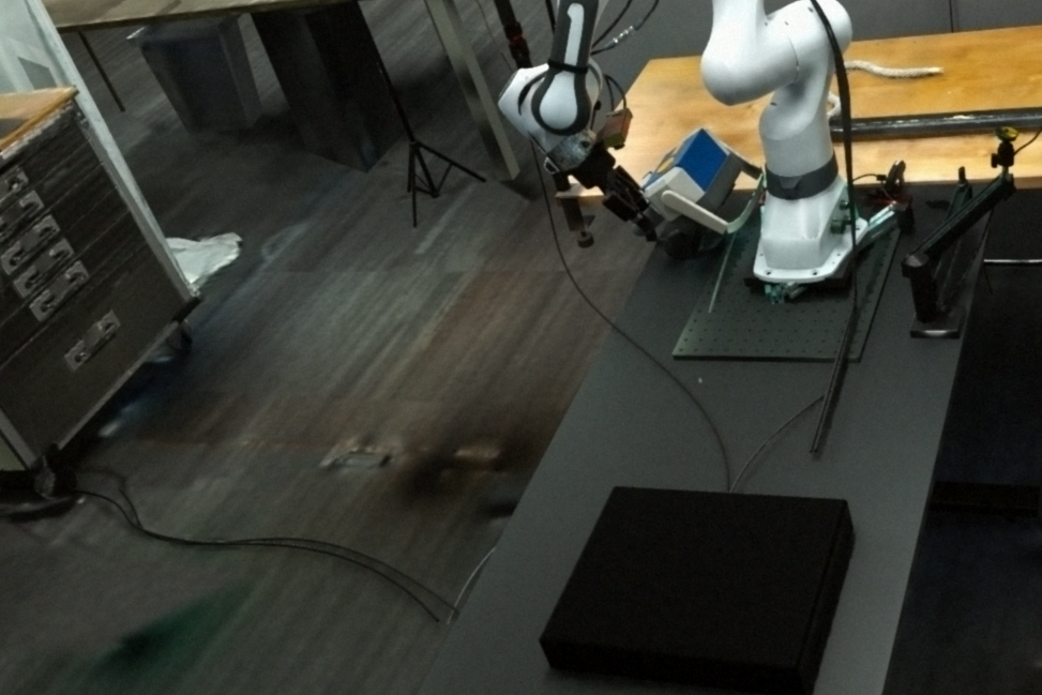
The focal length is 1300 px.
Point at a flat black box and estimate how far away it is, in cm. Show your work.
Pixel: (636, 597)
Endpoints: (572, 568), (832, 600)
Size in pixels = √((832 − 572)² + (600 − 568)²) = 262 px
Actual size ≈ 33.5 cm
Distance = focal length × actual size / size in pixels = 1300 × 33.5 / 262 = 166.2 cm
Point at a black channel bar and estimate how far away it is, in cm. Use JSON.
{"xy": [901, 129], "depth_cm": 248.1}
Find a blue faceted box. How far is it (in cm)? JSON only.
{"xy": [705, 175], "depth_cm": 214.0}
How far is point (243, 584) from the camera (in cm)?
305.1
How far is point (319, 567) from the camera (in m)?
3.033
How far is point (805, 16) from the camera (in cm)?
197.7
